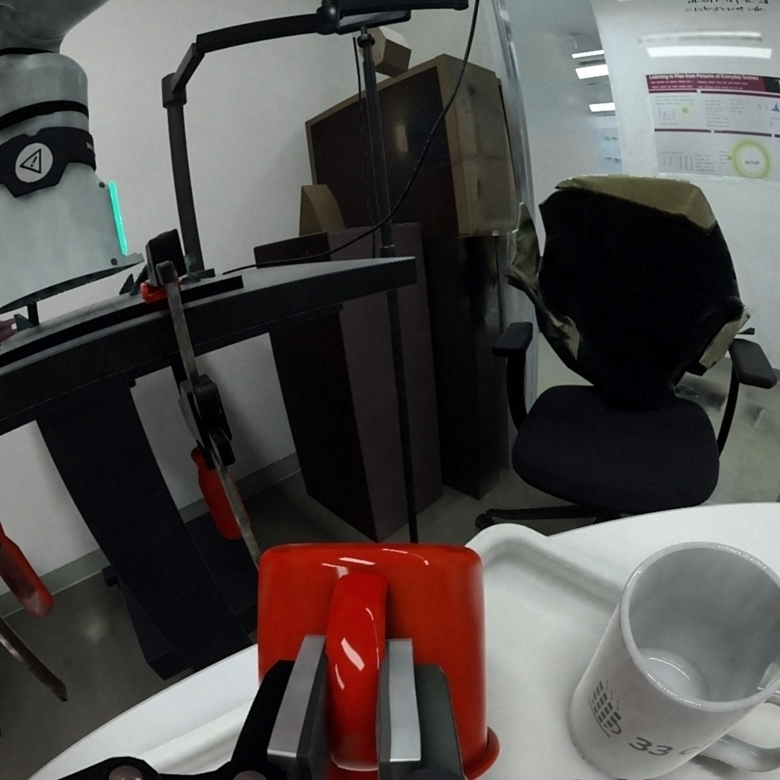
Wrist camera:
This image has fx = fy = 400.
fingertip approach distance the white mug at (676, 666) (centimetres): 6.0
the white mug at (676, 666) left or right of hand: right
vertical error from the gripper's centerline to the white mug at (676, 666), wrist view (centimetres): 9.4 down
